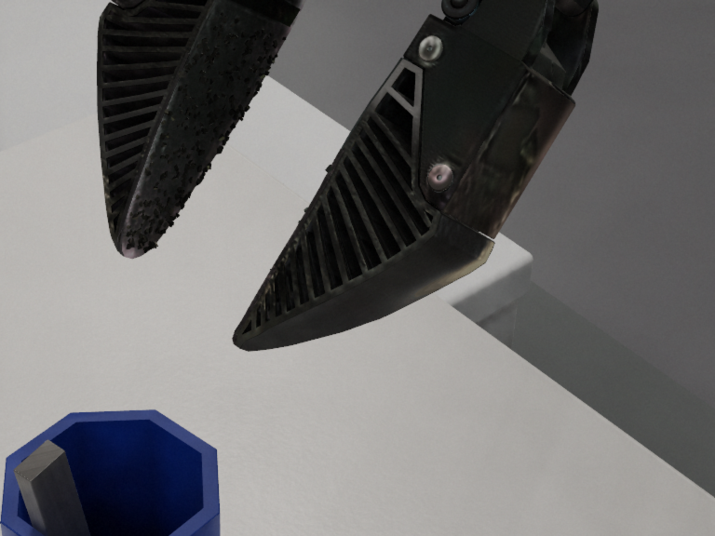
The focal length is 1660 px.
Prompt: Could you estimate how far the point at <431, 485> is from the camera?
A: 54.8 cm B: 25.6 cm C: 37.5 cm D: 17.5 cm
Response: A: 54.8 cm

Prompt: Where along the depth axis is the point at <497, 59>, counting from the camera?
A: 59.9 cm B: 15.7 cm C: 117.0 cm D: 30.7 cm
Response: D: 30.7 cm

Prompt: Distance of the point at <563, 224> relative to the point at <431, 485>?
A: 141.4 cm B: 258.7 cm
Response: A: 141.4 cm

